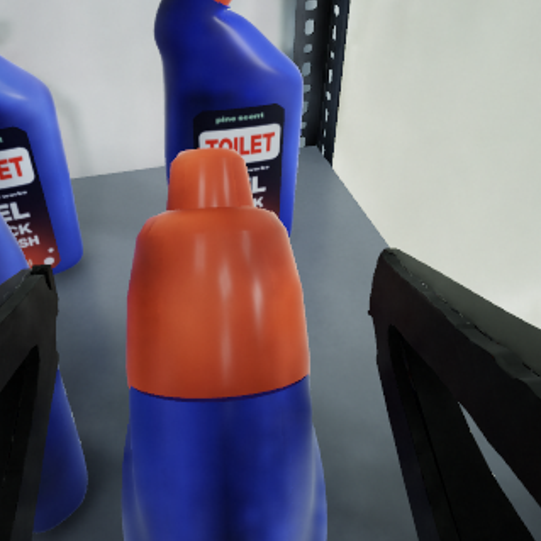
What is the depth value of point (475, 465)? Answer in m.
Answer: 0.088
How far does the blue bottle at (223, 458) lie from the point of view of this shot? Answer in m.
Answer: 0.082
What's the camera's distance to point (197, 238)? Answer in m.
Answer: 0.083
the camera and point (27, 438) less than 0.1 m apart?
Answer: yes
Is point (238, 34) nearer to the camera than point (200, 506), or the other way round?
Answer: point (200, 506)
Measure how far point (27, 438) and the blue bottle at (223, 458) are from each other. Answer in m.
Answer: 0.031
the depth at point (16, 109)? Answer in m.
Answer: 0.282
